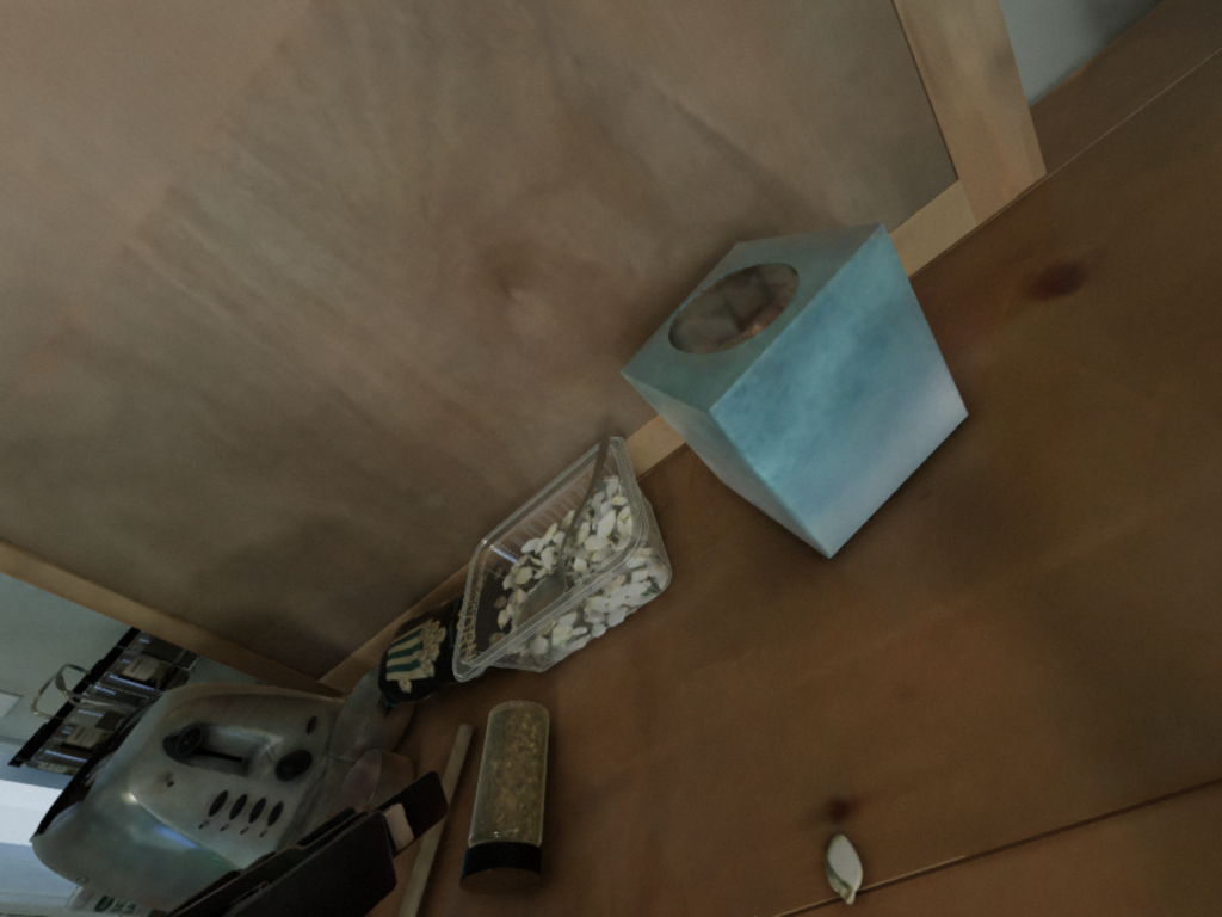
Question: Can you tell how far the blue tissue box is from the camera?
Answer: approximately 19.8 centimetres

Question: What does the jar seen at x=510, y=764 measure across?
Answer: approximately 4.0 centimetres

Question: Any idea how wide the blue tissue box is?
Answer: approximately 16.5 centimetres

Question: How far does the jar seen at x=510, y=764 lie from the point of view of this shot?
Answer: approximately 27.2 centimetres

